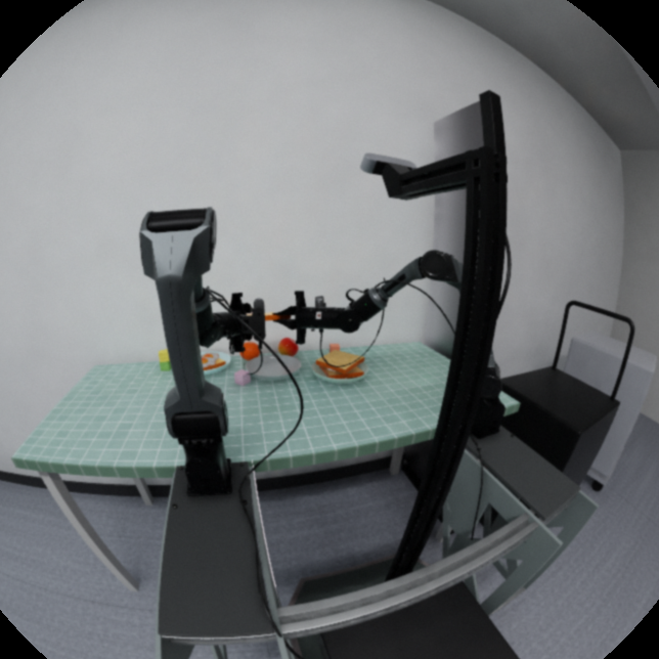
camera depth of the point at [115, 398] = 67.6 centimetres.
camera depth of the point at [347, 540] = 99.4 centimetres.
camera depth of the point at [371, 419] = 67.5 centimetres.
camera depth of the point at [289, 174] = 93.2 centimetres.
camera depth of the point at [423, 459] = 129.3 centimetres.
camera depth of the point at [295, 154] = 91.5 centimetres.
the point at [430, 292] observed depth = 122.3 centimetres.
